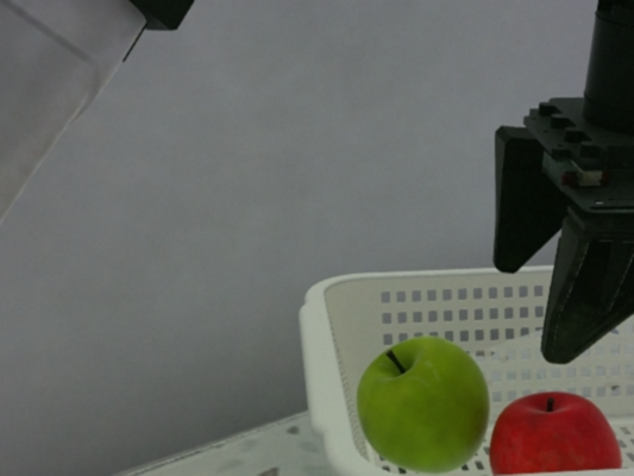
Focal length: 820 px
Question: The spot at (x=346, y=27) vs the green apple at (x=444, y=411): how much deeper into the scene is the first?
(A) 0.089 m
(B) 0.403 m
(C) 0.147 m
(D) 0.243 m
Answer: (C) 0.147 m

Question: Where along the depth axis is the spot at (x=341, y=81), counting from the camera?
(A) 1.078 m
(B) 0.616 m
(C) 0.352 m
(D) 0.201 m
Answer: (B) 0.616 m

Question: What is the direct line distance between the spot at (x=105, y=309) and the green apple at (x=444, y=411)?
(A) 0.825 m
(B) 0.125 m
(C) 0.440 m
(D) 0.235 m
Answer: (D) 0.235 m

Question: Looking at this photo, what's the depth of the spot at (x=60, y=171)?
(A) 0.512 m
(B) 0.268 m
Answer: (A) 0.512 m

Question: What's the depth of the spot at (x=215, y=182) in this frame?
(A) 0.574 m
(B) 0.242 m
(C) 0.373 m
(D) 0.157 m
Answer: (A) 0.574 m

